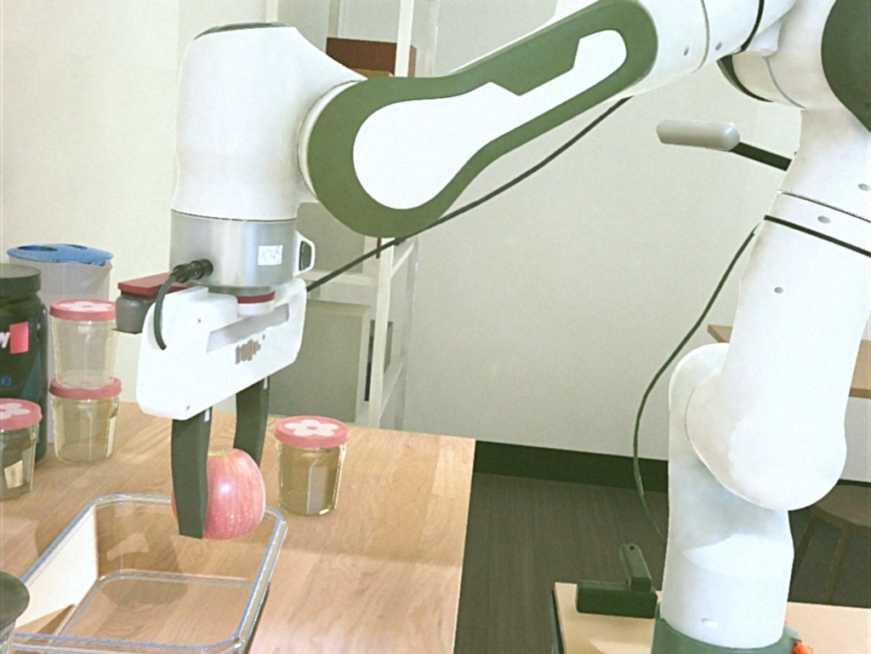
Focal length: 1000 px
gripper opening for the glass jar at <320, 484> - 7.0 centimeters.
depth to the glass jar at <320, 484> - 112.0 centimeters.
